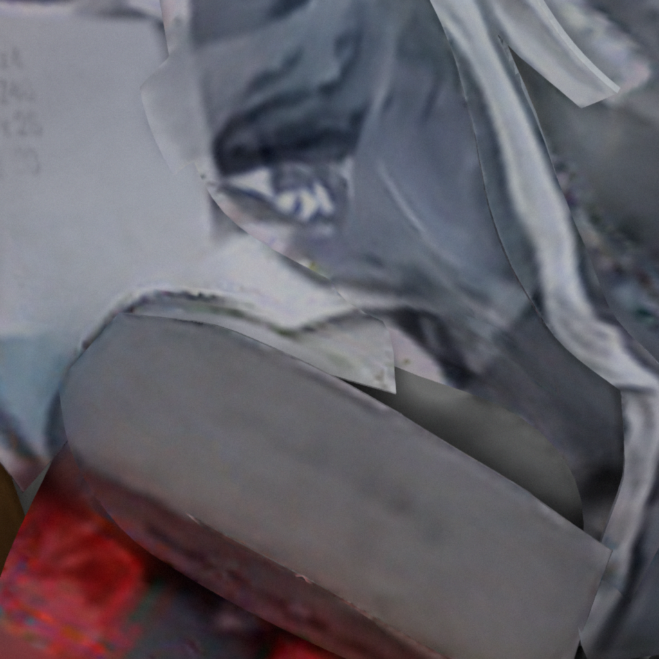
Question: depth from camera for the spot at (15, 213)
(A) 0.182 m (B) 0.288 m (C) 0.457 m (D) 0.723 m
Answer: D

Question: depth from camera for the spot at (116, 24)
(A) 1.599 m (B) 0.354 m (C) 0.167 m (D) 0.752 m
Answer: D

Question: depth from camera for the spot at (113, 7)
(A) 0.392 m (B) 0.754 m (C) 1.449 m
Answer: B

